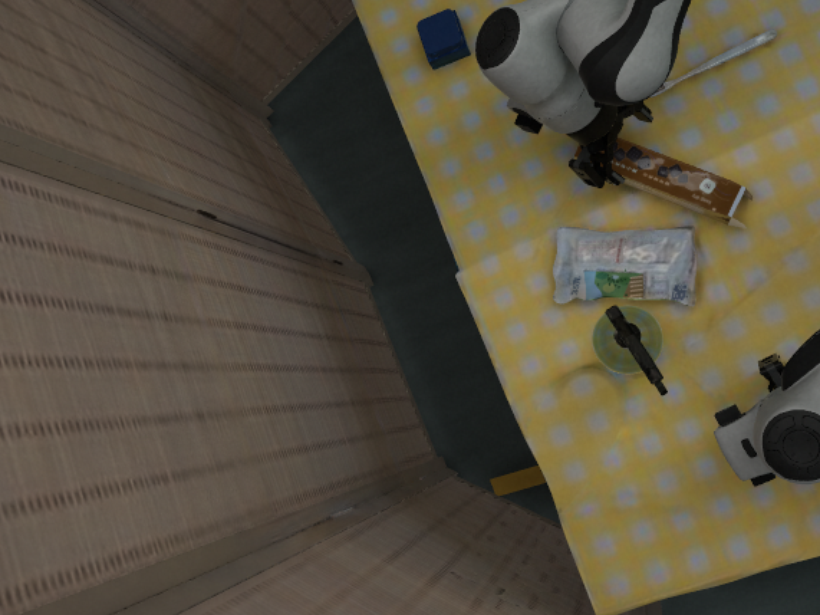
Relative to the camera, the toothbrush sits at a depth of 1.3 m.
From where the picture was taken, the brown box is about 1.2 m away.
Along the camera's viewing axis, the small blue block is 1.3 m out.
